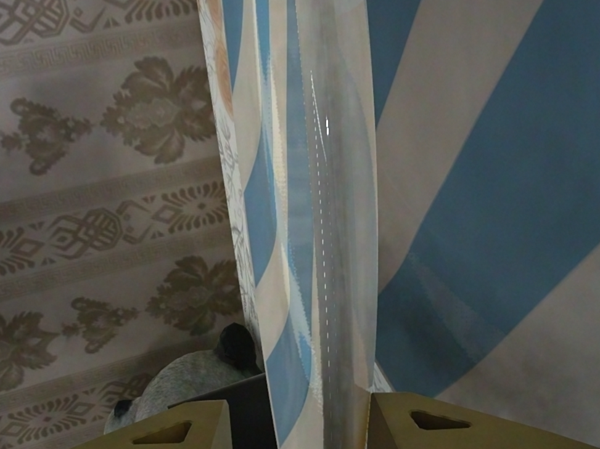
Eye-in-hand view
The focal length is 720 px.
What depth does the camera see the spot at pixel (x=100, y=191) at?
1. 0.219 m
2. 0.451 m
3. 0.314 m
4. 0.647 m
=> 2. 0.451 m
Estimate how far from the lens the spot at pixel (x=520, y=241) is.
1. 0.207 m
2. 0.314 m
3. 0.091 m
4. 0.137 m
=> 4. 0.137 m
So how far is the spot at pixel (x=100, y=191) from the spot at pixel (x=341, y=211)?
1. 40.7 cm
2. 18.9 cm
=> 1. 40.7 cm
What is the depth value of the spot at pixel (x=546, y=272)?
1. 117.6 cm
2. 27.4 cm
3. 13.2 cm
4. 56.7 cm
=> 3. 13.2 cm
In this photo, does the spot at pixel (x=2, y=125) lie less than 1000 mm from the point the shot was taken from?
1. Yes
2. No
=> 1. Yes
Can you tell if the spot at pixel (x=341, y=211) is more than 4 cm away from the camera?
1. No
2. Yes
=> 2. Yes
